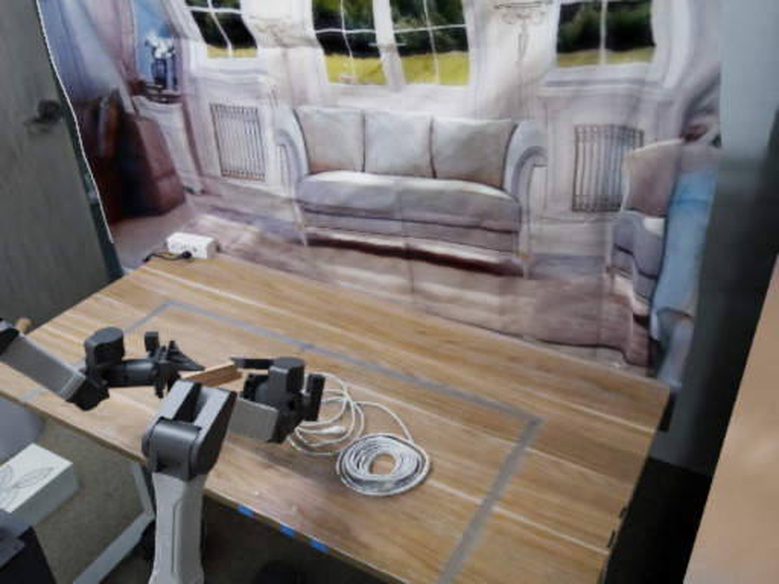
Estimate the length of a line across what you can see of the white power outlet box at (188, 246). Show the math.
Actual span ≈ 14.3 cm
Edge pixels: (169, 246), (215, 246)
Span in the image = 215 − 169 = 46 px
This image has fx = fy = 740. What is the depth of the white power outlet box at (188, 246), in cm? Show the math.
Depth = focal length × actual span ÷ span in the image = 740 × 14.3 ÷ 46 = 230.0 cm
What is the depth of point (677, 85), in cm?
137.2
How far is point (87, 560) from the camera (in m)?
2.364
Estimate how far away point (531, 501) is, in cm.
139.7
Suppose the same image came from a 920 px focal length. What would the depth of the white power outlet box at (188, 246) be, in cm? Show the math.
Depth = focal length × actual span ÷ span in the image = 920 × 14.3 ÷ 46 = 286.0 cm
